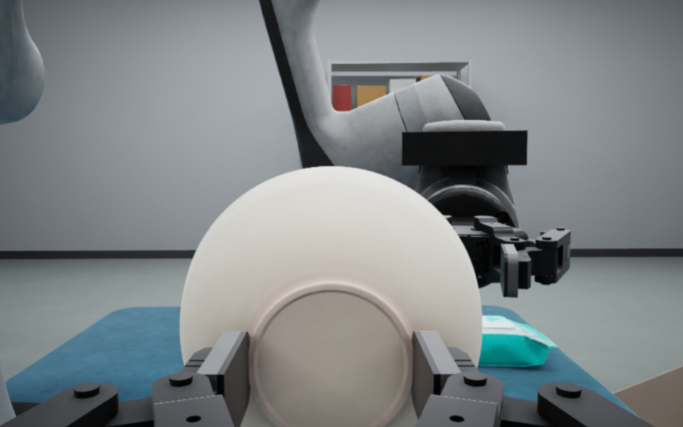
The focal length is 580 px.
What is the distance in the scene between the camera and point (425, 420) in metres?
0.097

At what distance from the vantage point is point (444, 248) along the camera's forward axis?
7.49 inches

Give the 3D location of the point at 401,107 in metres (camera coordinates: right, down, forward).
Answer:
(0.054, -0.095, 0.516)

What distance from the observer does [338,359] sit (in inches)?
6.73

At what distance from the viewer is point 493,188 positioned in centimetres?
45.0

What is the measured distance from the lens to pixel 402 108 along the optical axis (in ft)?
1.691

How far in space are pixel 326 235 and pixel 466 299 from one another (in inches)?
2.02

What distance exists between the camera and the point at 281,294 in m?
0.170

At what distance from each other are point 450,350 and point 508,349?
22.80 inches

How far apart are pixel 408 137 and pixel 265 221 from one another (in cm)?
26.8

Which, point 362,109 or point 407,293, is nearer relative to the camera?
point 407,293

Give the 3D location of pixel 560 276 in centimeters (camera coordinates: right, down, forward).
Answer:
(12.7, 3.7, 33.7)

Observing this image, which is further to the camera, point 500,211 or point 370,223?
point 500,211

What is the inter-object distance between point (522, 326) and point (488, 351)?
0.077 metres

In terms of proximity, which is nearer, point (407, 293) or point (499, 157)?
point (407, 293)

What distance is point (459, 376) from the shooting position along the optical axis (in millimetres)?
130

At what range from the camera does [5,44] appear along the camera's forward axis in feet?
1.608
